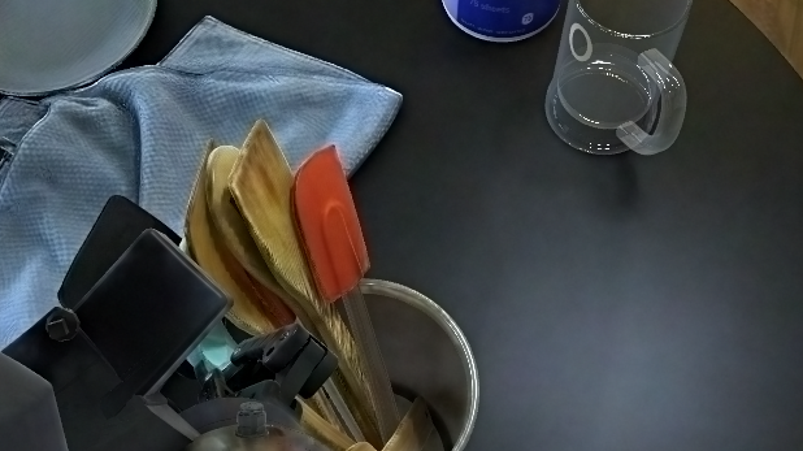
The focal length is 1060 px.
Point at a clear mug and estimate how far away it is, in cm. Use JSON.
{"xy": [591, 87], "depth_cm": 82.2}
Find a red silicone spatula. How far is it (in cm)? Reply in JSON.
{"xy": [315, 213], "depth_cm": 62.4}
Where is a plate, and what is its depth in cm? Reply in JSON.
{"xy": [90, 12], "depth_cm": 97.0}
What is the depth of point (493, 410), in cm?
78.9
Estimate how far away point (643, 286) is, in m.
0.834
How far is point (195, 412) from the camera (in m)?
0.414
